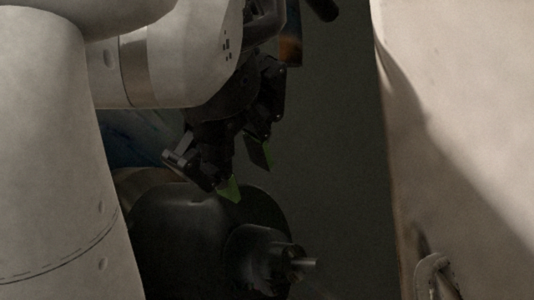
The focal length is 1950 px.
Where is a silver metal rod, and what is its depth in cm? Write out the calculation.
Pixel: (303, 262)
Endpoints: (290, 264), (323, 264)
Span in the image = 323 - 290 = 33 px
Real span ≈ 3.5 cm
Depth = focal length * real span / span in the image = 1950 * 3.5 / 33 = 206.8 cm
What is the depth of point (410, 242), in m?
1.437
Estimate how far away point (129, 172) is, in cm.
211.1
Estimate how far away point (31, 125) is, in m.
0.981
